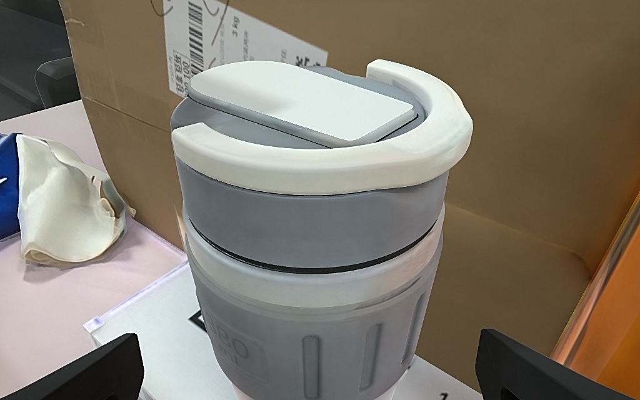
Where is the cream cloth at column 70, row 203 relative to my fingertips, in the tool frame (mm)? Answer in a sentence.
The TCP reaches the cream cloth at column 70, row 203 after a tool-frame translation of 241 millimetres left, 81 millimetres down and 306 millimetres forward.

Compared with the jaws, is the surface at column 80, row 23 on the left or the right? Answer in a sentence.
In this image, the surface at column 80, row 23 sits on the gripper's left.

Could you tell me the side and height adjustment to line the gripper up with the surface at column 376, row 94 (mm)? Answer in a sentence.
To center the surface at column 376, row 94 on the tool axis, the gripper moves 19 millimetres right and 62 millimetres up.

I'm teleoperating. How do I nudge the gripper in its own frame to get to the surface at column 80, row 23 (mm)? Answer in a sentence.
In gripper coordinates, the offset from the fingertips to the surface at column 80, row 23 is 180 millimetres left, 84 millimetres up and 274 millimetres forward.

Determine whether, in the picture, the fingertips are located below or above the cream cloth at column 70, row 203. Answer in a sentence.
The fingertips appear below the cream cloth at column 70, row 203 in the picture.

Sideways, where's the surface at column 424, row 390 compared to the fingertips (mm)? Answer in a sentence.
For the fingers to line up with the surface at column 424, row 390, the hand should shift 53 millimetres right.

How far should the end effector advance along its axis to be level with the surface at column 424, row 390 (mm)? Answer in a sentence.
In the pointing direction, the distance still to close between the jaws and the surface at column 424, row 390 is 62 millimetres.

